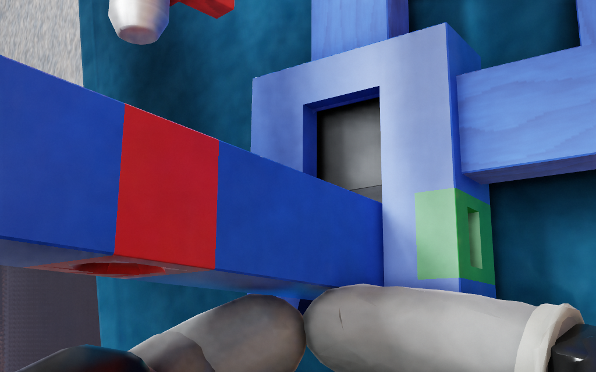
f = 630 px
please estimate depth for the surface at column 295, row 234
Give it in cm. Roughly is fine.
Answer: About 11 cm.
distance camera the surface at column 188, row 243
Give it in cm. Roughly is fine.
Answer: About 9 cm from the camera.
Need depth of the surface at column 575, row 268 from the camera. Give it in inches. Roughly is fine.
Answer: The depth is 5 in.
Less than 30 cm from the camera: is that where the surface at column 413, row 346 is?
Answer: yes
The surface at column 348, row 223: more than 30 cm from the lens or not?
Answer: no
